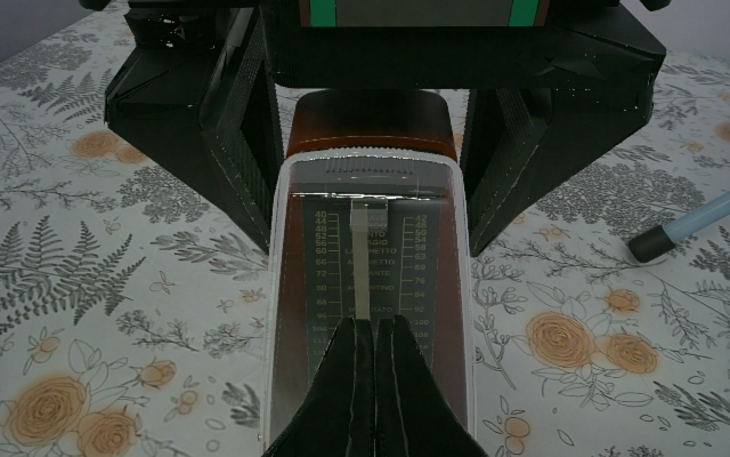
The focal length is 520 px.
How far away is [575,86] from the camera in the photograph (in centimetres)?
9.2

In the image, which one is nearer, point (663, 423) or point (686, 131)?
point (663, 423)

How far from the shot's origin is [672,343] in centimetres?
30.9

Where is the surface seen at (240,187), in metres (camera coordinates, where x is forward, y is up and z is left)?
(0.124, 0.010, 0.030)

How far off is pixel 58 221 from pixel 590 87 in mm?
396

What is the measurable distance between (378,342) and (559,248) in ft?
1.014

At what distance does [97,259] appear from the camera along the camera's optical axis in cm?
35.7

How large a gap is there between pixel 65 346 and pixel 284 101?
0.293 metres

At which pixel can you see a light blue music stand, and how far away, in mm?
(656,239), 338 mm

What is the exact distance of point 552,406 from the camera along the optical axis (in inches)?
11.07

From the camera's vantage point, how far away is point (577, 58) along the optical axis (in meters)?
0.090

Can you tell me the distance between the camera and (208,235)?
1.226ft

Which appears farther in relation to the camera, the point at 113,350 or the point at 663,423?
the point at 113,350

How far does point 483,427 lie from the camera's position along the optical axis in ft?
0.894

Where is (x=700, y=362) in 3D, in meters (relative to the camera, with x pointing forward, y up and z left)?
(0.300, -0.077, -0.193)

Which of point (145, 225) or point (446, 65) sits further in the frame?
point (145, 225)

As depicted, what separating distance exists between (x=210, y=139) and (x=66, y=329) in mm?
271

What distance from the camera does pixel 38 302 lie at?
13.05 inches
